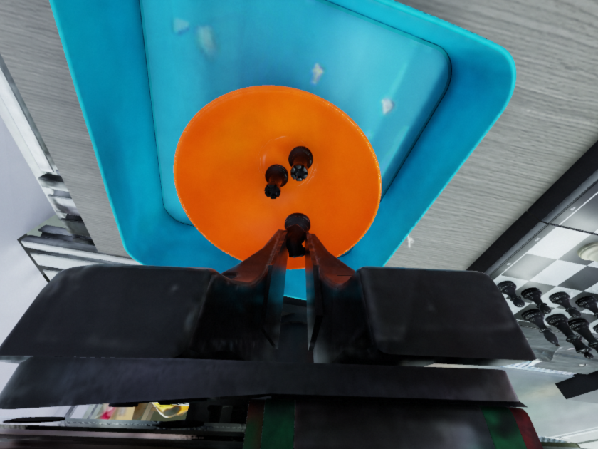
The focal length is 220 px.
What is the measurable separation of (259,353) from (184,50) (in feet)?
0.548

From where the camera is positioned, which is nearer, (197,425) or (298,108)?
(197,425)

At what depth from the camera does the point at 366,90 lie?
0.142 metres

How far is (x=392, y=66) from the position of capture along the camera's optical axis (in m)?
0.133

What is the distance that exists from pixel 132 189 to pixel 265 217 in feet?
0.299

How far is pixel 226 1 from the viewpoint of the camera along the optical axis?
12.1 cm

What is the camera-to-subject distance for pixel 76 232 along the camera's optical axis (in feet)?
0.838

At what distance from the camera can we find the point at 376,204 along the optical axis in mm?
125

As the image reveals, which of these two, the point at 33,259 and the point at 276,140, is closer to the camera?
the point at 276,140

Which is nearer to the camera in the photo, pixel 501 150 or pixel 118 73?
pixel 118 73

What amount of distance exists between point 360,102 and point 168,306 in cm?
15.8

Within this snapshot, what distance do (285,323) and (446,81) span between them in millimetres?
255

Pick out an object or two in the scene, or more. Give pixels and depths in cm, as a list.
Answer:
- black chess queen [585,332]: 24.9 cm
- black chess rook [280,175]: 16.5 cm

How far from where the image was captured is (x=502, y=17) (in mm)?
120

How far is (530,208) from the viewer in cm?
18.9

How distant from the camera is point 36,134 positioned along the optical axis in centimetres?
19.5

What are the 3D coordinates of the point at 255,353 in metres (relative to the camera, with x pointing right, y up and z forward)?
(-0.013, -0.040, 0.070)

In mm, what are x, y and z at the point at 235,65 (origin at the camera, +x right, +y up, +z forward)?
(-38, 97, 138)
